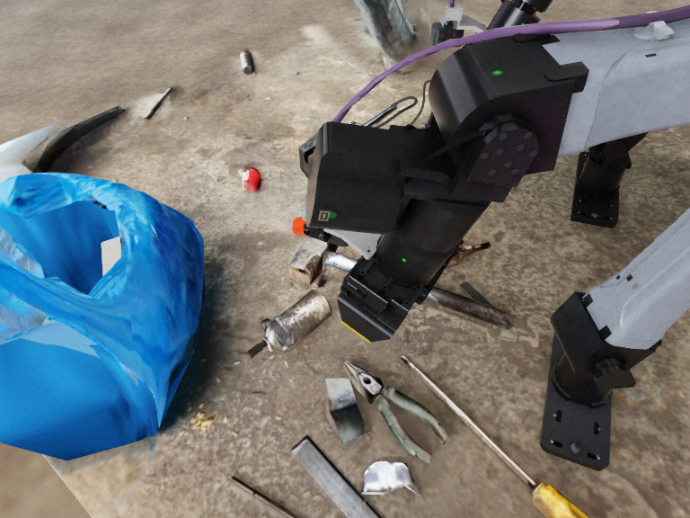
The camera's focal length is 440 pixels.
The crumpled scrap at (381, 470): less than 26 inches from camera? Answer yes or no. Answer: Yes
The pliers at (359, 376): less than 50 inches from camera? Answer yes or no. Answer: Yes
The blue plastic bag at (98, 276): less than 20 inches from camera? Answer yes or no. Answer: No
The screwdriver at (551, 500): less than 14 inches from camera? Answer yes or no. Answer: No
The flat grey metal bar at (319, 468): less than 10 inches from camera? Answer yes or no. Answer: No
